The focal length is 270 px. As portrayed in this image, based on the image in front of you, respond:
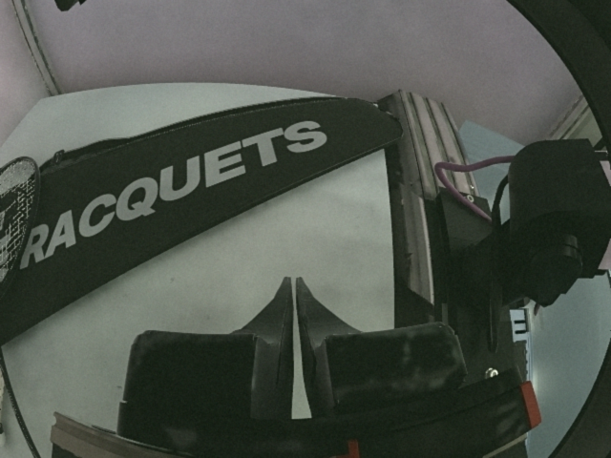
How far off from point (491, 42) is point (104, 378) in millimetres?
596

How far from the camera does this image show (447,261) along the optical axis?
21.9cm

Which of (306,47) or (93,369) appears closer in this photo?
(93,369)

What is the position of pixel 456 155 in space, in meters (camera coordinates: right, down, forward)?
(0.201, -0.099, 0.305)

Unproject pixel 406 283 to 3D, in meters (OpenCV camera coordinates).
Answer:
(0.090, 0.049, 0.223)

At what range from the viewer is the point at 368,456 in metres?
0.022

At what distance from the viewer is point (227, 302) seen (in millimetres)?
191

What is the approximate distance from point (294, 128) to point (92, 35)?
446 millimetres

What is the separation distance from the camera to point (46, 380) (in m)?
0.128

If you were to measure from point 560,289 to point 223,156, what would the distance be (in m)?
0.298

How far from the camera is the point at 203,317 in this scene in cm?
18.3

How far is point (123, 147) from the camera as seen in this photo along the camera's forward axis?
9.74 inches

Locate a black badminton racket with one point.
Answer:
(31, 210)

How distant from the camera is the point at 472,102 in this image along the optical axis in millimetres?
355

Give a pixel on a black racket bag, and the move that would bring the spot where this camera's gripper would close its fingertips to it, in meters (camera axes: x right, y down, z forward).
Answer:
(172, 190), offset (-0.119, -0.061, 0.086)

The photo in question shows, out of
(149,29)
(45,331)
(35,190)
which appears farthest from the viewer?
(149,29)

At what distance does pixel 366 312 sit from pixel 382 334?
176 mm

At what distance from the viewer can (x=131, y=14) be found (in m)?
0.261

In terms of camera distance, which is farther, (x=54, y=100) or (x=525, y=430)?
(x=54, y=100)
